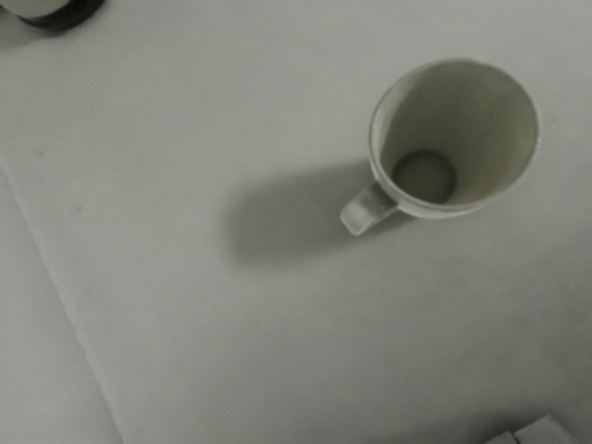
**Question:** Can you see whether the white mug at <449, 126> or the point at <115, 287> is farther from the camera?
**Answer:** the point at <115, 287>

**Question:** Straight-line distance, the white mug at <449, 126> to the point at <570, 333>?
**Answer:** 6.3 in

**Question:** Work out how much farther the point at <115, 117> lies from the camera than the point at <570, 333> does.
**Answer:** 4.7 in

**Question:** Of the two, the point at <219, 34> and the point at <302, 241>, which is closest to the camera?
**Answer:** the point at <302, 241>

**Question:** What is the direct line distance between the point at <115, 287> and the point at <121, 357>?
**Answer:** 2.6 in

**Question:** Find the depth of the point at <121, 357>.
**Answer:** 11.6 in

